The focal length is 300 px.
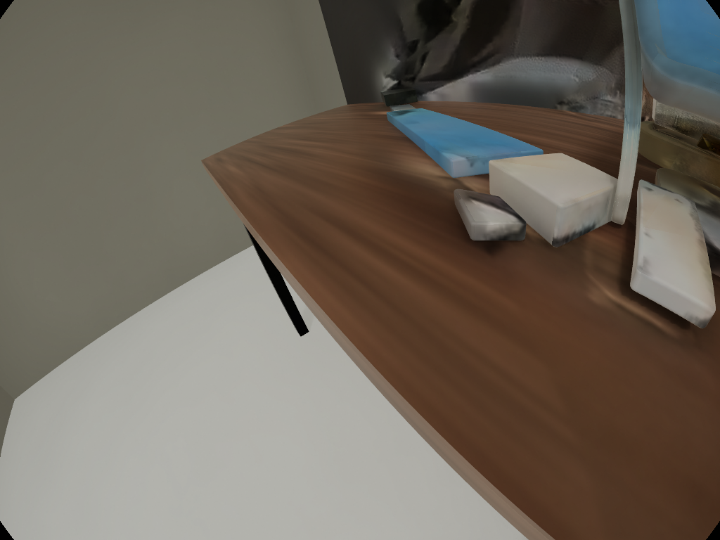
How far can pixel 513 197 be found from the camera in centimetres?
16.5

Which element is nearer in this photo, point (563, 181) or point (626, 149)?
point (626, 149)

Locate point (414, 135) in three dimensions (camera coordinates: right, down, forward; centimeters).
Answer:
(6.3, -15.7, 32.4)

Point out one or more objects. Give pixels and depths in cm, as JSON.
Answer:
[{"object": "long white block", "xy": [669, 276], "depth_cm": 7.5}, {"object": "small diamond-shaped block", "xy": [499, 215], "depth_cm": 15.1}, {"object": "flat blue block", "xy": [469, 155], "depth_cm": 22.2}]

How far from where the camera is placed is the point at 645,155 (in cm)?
20.0

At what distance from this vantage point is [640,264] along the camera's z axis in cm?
8.5

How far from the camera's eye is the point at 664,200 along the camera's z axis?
0.364 feet

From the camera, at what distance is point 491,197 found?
0.169m

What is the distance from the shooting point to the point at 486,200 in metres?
0.167

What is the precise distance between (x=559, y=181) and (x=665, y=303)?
3.62 inches

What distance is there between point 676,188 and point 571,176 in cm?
10.8

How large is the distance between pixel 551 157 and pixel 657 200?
8.1cm

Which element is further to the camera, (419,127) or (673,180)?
(419,127)

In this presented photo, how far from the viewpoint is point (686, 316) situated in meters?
0.067

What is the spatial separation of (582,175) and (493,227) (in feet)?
0.239

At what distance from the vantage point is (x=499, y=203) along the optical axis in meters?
0.162

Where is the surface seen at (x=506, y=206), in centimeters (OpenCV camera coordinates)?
(8.4, -3.7, 15.7)

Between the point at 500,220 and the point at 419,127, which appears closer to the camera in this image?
the point at 500,220
